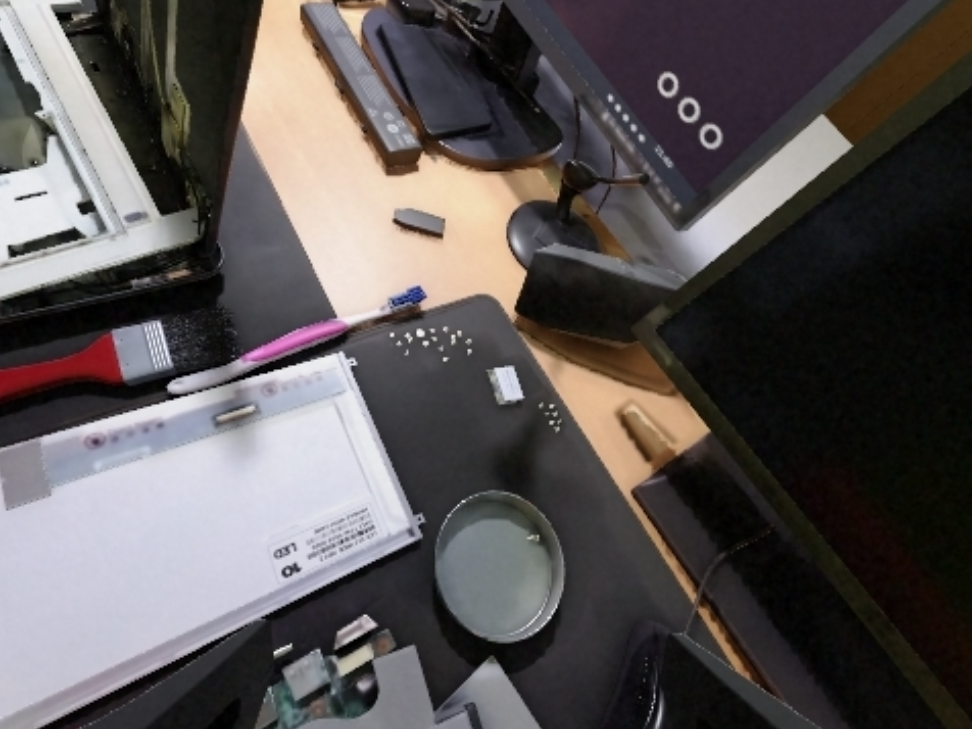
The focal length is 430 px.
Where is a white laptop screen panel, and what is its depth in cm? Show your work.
Position in the image: (213, 544)
Opposite edges: (72, 428), (184, 655)
Size in pixels = √((184 - 72)² + (655 - 428)²) = 253 px
Real size ≈ 14.5 cm
Depth = focal length · real size / size in pixels = 430 · 14.5 / 253 = 24.6 cm
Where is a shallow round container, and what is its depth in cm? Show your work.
Position in the image: (489, 562)
Opposite edges: (432, 566), (563, 566)
Size in pixels = 563 - 432 = 131 px
Real size ≈ 8.9 cm
Depth = focal length · real size / size in pixels = 430 · 8.9 / 131 = 29.2 cm
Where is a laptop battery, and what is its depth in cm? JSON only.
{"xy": [380, 107], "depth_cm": 41.2}
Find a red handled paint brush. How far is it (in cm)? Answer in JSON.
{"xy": [154, 350], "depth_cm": 27.8}
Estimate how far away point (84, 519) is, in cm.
23.9
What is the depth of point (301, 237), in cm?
35.8
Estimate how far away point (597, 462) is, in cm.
35.0
